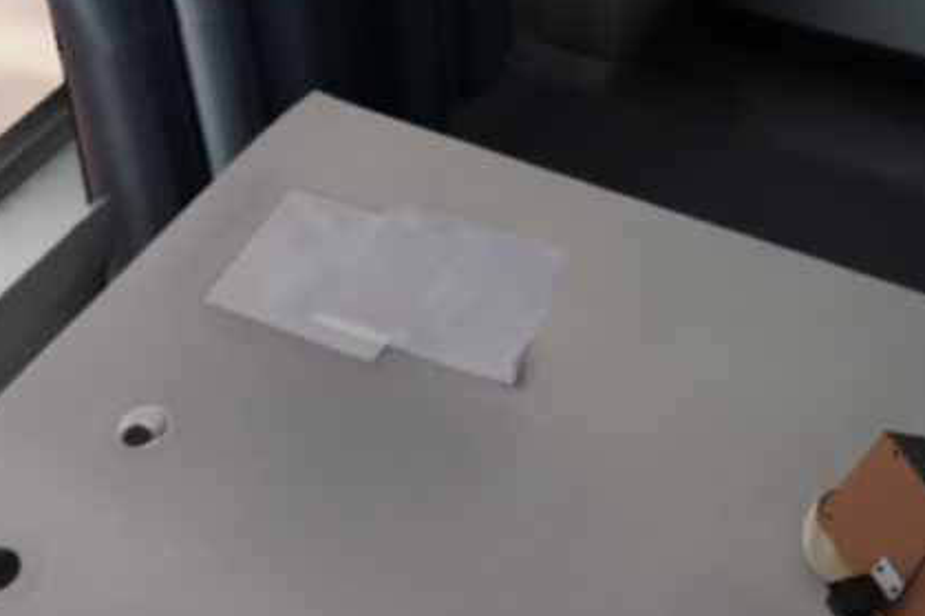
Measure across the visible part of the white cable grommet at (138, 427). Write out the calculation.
Real size ≈ 5.3 cm
Edge pixels: (117, 427), (171, 427)
Size in pixels = 171 - 117 = 54 px
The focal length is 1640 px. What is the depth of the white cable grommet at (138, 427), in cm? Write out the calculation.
Distance = focal length × real size / size in pixels = 1640 × 5.3 / 54 = 161.0 cm
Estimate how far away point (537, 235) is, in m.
1.71
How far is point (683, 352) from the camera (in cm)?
157.3
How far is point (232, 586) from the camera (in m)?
1.42
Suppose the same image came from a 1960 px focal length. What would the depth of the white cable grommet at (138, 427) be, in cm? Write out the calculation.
Distance = focal length × real size / size in pixels = 1960 × 5.3 / 54 = 192.4 cm
